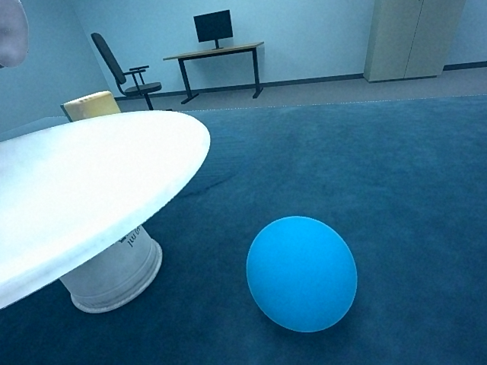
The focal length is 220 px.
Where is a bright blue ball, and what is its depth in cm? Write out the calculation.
Position in the image: (304, 268)
Edge pixels: (246, 274), (356, 274)
Size in pixels = 356 - 246 = 110 px
Physical size ≈ 5.7 cm
Depth = focal length · physical size / size in pixels = 220 · 5.7 / 110 = 11.4 cm
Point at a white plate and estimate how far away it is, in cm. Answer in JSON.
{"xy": [87, 161], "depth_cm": 16.3}
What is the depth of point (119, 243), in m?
0.151
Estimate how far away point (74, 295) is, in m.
0.157
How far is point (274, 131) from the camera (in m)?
0.399
